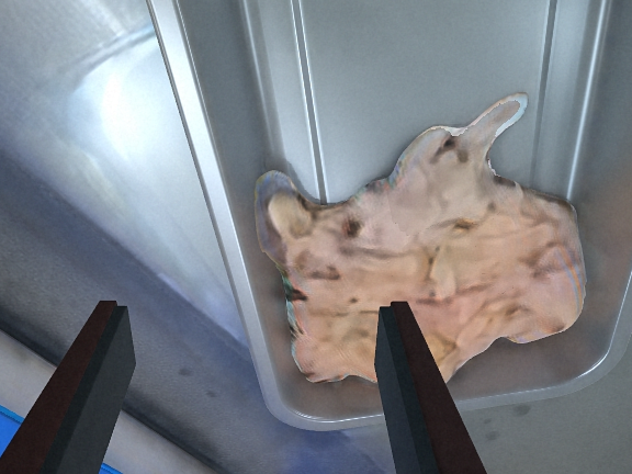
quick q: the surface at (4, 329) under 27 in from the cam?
Yes

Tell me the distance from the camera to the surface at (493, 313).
It's about 13.7 in away.

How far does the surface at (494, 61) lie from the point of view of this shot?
Roughly 10.8 in from the viewpoint.

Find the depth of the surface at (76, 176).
Looks like 11.5 in.

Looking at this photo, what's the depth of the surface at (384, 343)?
It's about 5.5 in away.

